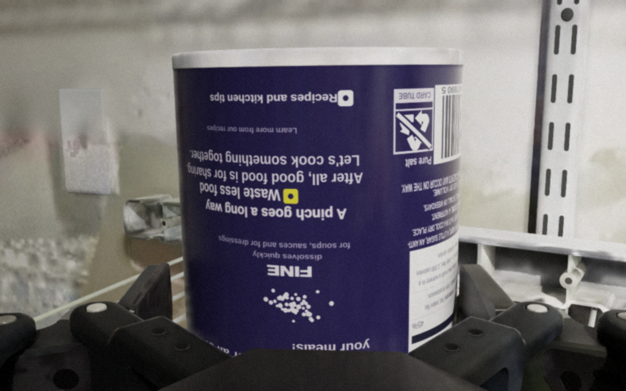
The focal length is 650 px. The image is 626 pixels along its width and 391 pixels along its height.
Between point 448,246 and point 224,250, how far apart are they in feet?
0.202

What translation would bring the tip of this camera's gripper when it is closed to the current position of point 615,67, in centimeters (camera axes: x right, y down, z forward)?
(19.8, -11.2, 22.1)

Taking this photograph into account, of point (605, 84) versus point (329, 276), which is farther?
point (605, 84)

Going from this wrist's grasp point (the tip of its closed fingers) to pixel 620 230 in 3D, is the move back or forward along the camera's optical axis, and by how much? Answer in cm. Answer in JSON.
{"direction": "forward", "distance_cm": 23.7}

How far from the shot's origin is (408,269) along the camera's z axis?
169mm

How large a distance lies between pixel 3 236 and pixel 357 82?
0.669 m

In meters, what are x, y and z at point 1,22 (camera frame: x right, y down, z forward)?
(-0.317, -0.176, 0.664)

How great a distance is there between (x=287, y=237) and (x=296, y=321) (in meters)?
0.022

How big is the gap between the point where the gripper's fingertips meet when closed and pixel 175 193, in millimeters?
418

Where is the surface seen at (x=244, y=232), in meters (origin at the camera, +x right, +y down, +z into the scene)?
(-0.017, 0.009, 0.165)

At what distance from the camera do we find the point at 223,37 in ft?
1.816

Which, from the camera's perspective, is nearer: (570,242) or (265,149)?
(265,149)

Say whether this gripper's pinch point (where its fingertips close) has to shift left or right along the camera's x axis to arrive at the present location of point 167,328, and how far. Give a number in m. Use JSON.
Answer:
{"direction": "left", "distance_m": 0.029}

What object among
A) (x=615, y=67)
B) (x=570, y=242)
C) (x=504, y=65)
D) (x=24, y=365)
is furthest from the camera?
(x=504, y=65)

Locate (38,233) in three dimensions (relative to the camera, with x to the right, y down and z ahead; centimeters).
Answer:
(-29.2, 4.0, 69.4)

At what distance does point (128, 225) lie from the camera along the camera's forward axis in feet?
1.845

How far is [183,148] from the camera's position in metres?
0.179

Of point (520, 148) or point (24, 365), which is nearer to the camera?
point (24, 365)

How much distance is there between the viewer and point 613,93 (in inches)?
17.03

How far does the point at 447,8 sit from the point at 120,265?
1.305ft

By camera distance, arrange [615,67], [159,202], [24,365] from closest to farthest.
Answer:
[24,365] < [615,67] < [159,202]

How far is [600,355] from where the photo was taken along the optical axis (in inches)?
5.53

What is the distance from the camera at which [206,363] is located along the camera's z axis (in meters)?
0.113

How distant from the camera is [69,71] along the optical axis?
0.635 meters

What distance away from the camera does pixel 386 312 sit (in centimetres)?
16.7

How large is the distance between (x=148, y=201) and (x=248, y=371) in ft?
1.587

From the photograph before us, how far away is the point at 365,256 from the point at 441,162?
0.033 meters
